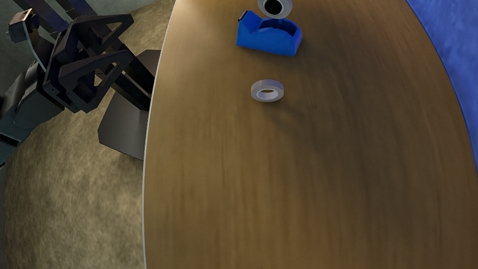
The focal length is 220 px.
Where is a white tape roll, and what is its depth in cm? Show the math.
Location: (276, 85)
Endpoints: (251, 90), (283, 90)
Size in the image = 283 - 251 = 32 px
Actual size ≈ 4.3 cm
Depth = focal length * actual size / size in the image = 220 * 4.3 / 32 = 29.6 cm
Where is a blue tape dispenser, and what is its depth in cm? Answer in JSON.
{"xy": [289, 38], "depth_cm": 30.3}
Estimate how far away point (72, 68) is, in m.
0.147
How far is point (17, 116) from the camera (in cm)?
14.9
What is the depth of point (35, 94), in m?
0.148
